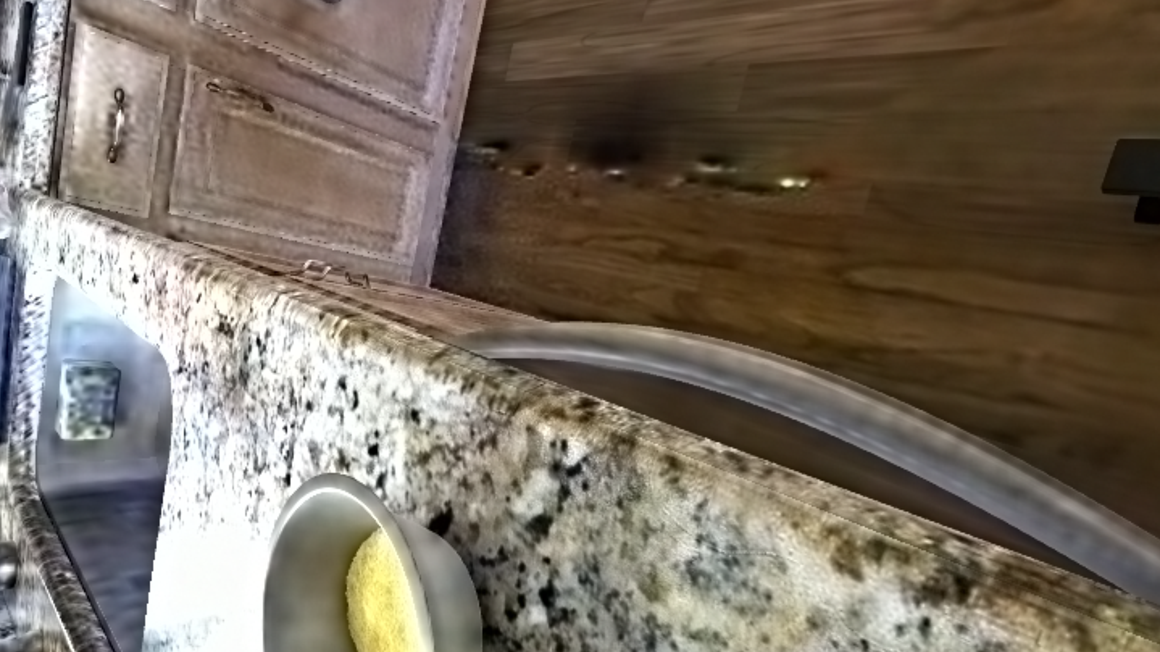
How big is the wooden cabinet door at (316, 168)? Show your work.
True span ≈ 55.6 cm
Endpoints: (177, 138), (427, 193)
Apparent span = √((427 − 177)² + (193 − 138)²) = 256 px
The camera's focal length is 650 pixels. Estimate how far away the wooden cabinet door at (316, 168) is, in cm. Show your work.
Distance from the camera = focal length × true span / apparent span = 650 × 55.6 / 256 = 141.2 cm
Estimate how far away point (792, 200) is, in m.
1.132
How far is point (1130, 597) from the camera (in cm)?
15.2
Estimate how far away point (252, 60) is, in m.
1.309
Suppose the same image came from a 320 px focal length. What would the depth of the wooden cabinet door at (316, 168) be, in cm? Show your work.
Distance from the camera = focal length × true span / apparent span = 320 × 55.6 / 256 = 69.5 cm
